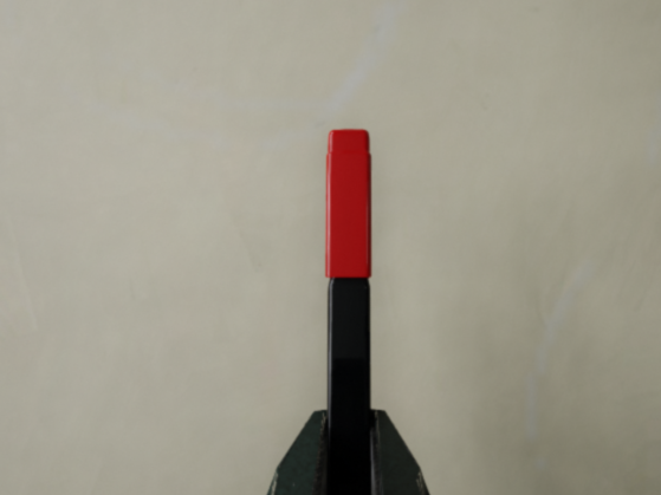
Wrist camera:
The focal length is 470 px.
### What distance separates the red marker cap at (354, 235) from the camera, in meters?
It's roughly 0.107 m from the lens.

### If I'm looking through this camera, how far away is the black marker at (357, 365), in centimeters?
It's roughly 10.5 cm from the lens.

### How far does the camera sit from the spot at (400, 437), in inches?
3.9 in from the camera.

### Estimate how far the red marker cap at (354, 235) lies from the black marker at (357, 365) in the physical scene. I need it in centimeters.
Close to 2.9 cm.

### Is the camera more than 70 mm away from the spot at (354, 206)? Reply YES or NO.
YES

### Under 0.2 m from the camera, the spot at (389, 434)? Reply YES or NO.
YES

